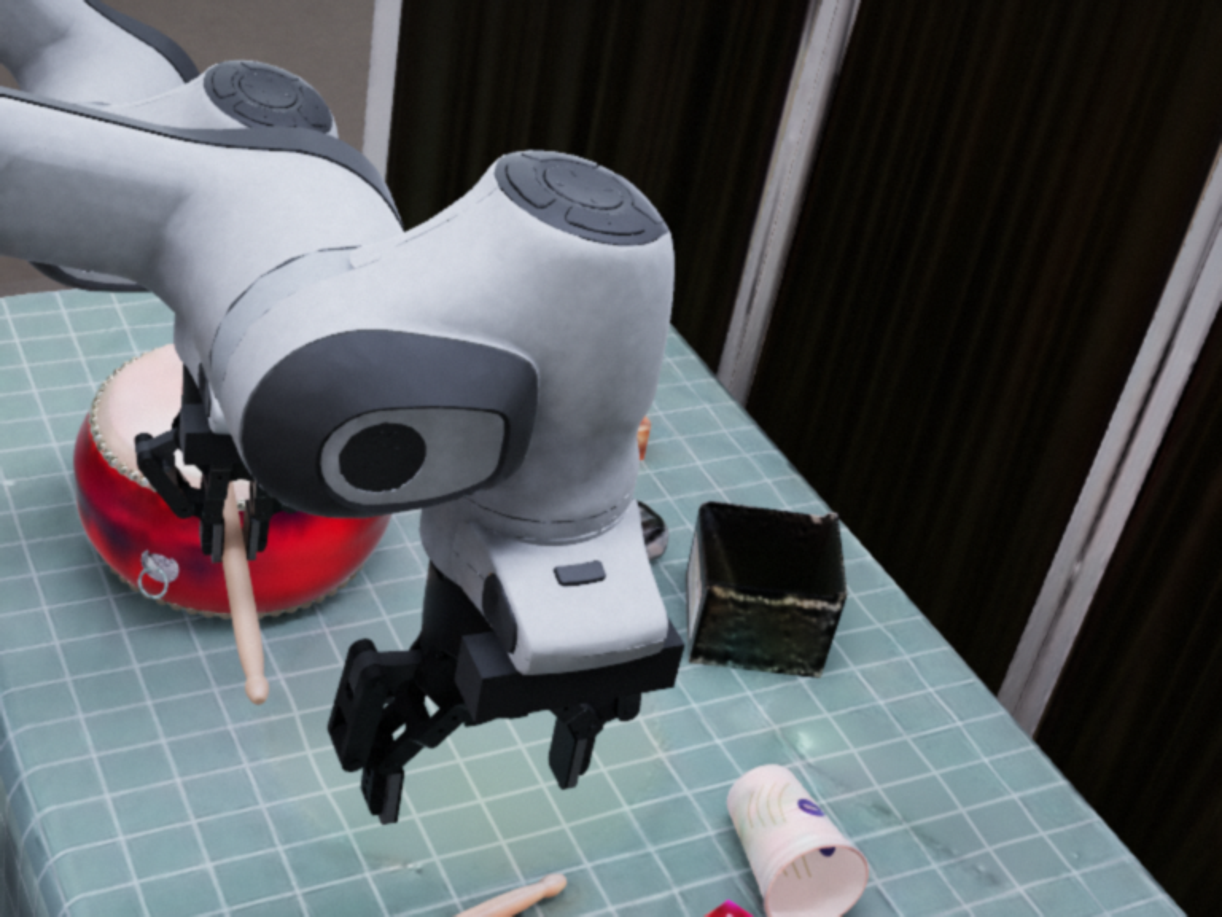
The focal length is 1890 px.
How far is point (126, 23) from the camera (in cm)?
109.6
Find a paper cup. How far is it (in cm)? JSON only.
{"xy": [788, 881], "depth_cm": 130.2}
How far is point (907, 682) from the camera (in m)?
1.490
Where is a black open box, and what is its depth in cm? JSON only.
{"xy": [790, 573], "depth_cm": 154.6}
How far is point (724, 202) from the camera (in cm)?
216.3
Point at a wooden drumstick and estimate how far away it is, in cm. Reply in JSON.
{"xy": [233, 573], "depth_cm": 121.5}
